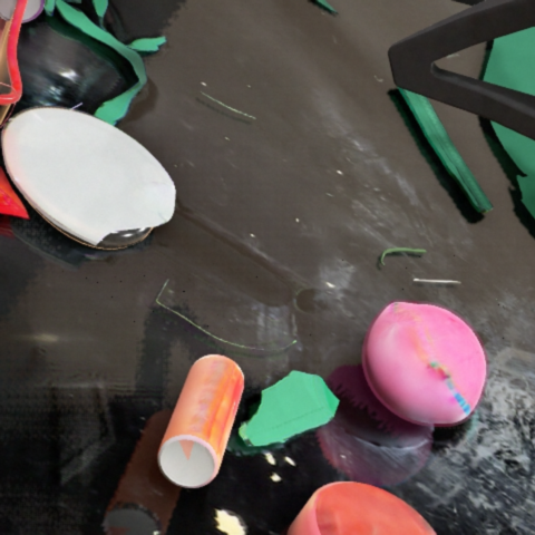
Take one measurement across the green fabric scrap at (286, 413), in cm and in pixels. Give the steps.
Actual span ≈ 1.8 cm
Edge pixels: (269, 388), (299, 433)
Span in pixels = √((299 − 269)² + (433 − 388)²) = 54 px
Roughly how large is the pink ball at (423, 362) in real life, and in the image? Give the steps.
Actual span ≈ 4.4 cm
Edge pixels: (363, 342), (486, 383)
Span in pixels = √((486 − 363)² + (383 − 342)²) = 130 px
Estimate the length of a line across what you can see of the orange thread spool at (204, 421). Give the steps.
Actual span ≈ 1.9 cm
Edge pixels: (174, 411), (230, 430)
Span in pixels = √((230 − 174)² + (430 − 411)²) = 59 px
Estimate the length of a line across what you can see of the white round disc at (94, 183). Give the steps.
Actual span ≈ 6.0 cm
Edge pixels: (21, 110), (147, 235)
Span in pixels = √((147 − 21)² + (235 − 110)²) = 177 px
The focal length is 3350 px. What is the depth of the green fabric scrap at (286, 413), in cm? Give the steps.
Depth = focal length × actual span ÷ span in pixels = 3350 × 1.8 ÷ 54 = 111.7 cm
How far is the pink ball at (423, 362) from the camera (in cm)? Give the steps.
Depth = focal length × actual span ÷ span in pixels = 3350 × 4.4 ÷ 130 = 113.4 cm
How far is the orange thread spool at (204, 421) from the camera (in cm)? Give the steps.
Depth = focal length × actual span ÷ span in pixels = 3350 × 1.9 ÷ 59 = 107.9 cm
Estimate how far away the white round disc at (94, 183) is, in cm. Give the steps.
Depth = focal length × actual span ÷ span in pixels = 3350 × 6.0 ÷ 177 = 113.6 cm
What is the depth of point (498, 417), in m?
1.173
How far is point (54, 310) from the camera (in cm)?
106.8
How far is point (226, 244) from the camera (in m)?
1.149
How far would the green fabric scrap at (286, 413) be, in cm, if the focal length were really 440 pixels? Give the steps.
Depth = focal length × actual span ÷ span in pixels = 440 × 1.8 ÷ 54 = 14.7 cm
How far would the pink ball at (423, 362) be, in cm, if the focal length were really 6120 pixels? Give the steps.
Depth = focal length × actual span ÷ span in pixels = 6120 × 4.4 ÷ 130 = 207.1 cm
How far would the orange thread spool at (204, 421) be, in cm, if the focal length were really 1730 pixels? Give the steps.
Depth = focal length × actual span ÷ span in pixels = 1730 × 1.9 ÷ 59 = 55.7 cm
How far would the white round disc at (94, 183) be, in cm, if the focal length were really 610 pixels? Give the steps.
Depth = focal length × actual span ÷ span in pixels = 610 × 6.0 ÷ 177 = 20.7 cm
